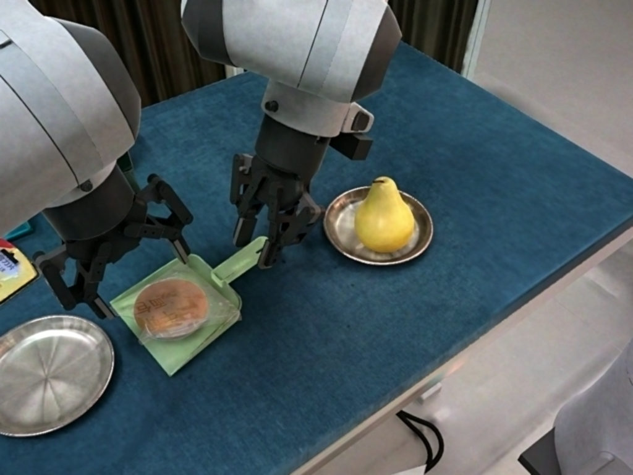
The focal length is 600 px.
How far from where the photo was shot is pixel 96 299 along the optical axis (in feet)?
1.900

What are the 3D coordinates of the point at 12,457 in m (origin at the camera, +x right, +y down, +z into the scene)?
(-0.284, 0.205, 0.564)

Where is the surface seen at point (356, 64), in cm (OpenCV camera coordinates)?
(3.2, -13.8, 48.3)

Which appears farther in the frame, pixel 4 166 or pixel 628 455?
pixel 628 455

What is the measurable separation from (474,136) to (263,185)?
397 millimetres

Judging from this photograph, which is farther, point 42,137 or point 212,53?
point 212,53

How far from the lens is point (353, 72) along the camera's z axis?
1.598 feet

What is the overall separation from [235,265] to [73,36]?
14.98 inches

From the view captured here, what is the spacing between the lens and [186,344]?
649mm

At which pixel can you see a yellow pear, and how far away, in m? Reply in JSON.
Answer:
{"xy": [386, 227], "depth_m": 0.708}

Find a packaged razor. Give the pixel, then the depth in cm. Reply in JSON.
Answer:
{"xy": [23, 273], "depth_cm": 71.0}

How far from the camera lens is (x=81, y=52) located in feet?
1.162

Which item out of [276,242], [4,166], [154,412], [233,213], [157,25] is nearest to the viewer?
[4,166]

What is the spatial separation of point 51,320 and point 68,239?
0.176 meters

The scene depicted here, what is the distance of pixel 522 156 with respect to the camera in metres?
0.886

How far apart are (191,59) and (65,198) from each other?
82.1cm

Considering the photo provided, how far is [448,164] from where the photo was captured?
87.1 centimetres

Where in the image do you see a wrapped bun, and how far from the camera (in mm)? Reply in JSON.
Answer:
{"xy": [191, 308], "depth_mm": 625}

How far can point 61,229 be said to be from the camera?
1.685 feet

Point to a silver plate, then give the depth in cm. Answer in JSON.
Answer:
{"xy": [75, 367], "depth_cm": 62.8}

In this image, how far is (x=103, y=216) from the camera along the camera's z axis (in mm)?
510
